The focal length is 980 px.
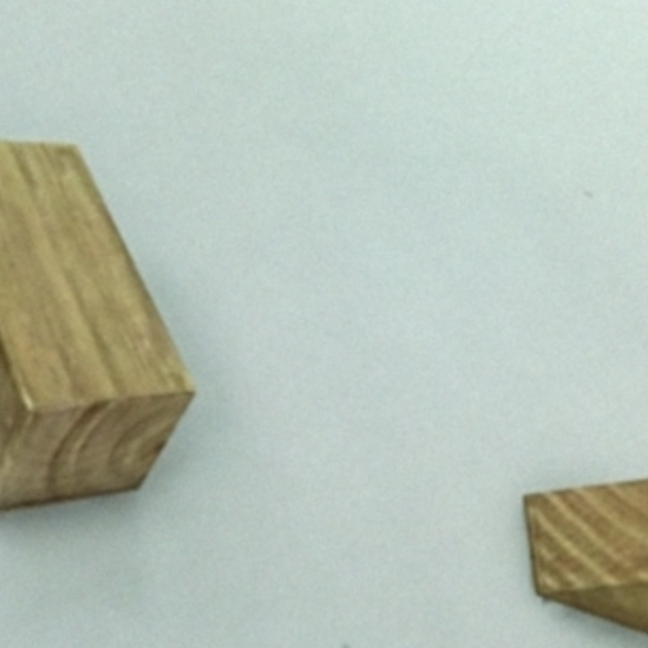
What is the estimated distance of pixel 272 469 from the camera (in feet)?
0.619

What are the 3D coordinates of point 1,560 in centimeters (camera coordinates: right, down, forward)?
(-5.1, 3.7, 14.9)

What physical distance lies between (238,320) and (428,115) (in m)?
0.138

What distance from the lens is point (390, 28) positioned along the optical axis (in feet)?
1.170

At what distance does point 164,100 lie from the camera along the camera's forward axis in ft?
0.848

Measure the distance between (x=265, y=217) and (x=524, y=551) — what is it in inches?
3.88

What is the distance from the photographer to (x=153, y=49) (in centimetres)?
27.4

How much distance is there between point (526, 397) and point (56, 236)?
0.127 m

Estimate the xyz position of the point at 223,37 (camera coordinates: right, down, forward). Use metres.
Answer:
(-0.031, -0.087, 0.297)

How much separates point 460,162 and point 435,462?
5.03 inches

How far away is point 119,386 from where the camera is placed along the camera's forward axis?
0.477 feet

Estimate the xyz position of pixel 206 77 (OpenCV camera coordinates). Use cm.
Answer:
(-3.4, -7.0, 27.7)

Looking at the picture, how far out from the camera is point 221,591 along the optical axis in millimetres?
165

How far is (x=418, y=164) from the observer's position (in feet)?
0.975

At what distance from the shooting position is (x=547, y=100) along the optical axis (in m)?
0.374

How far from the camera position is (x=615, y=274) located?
0.305m

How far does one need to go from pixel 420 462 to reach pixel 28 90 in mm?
129

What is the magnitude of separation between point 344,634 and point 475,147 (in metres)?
0.192
